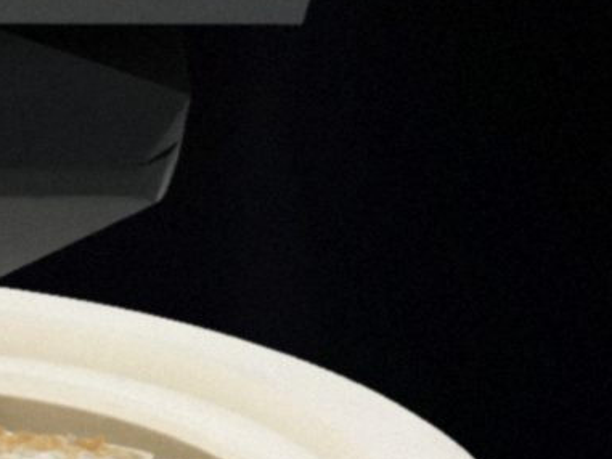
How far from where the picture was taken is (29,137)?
42.0 cm

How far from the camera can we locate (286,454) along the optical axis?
0.591 metres

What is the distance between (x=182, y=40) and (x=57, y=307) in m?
0.209

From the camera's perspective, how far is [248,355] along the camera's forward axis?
612 millimetres

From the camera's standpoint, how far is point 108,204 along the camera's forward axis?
0.431m

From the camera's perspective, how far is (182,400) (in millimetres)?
611

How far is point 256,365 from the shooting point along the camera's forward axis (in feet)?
1.995

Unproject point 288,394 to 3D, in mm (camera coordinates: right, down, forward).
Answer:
(-2, 22, 598)

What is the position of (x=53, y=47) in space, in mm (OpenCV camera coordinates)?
(-24, -17, 415)

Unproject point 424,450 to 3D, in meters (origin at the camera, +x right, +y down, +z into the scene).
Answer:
(0.015, 0.029, 0.577)

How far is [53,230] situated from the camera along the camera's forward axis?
0.440 m

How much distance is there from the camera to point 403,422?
58.7 centimetres

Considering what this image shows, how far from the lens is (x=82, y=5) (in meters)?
0.404
